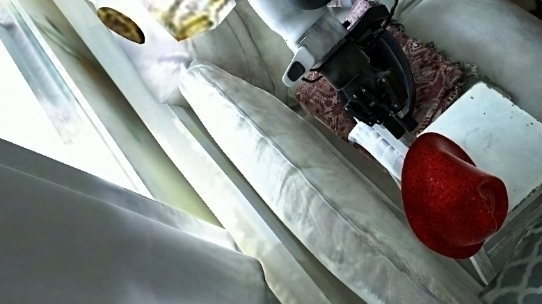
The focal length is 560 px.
**Question:** What depth does the camera see the red hat at pixel (446,209) at (cm)? Spell it out.
**Answer:** Ninety centimetres

**Question:** Range to the sofa back cushion at pixel (371,266) (cm)? Spell it out.
**Answer:** One hundred eleven centimetres

**Question:** Please tell me the depth of the spot at (466,106) as seen from the camera. (Unit: cm) Spell it out.
**Answer:** One hundred twenty-four centimetres

**Question:** distance from camera to the spot at (381,8) (cm)? Spell it out.
**Answer:** Ninety centimetres

**Question:** How far away does the spot at (344,88) sit from the point where this was shot (cm)? Spell it out.
**Answer:** Ninety-three centimetres

**Question:** Camera-to-spot at (497,282) range (cm)? Spell it out.
**Answer:** One hundred twenty-two centimetres

